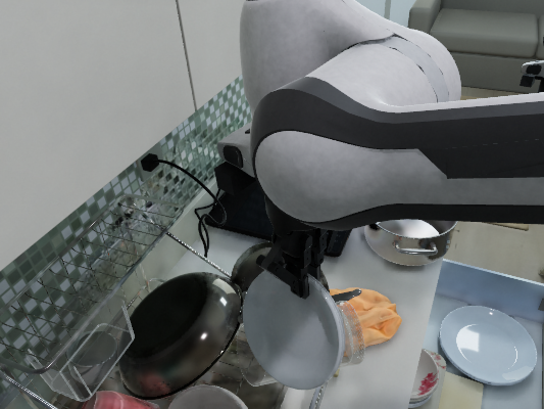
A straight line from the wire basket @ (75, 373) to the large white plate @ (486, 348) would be 1142mm long.
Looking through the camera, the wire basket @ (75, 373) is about 610mm away.
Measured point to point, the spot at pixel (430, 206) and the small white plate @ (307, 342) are 369mm apart.
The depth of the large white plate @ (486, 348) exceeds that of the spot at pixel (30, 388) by 538mm.
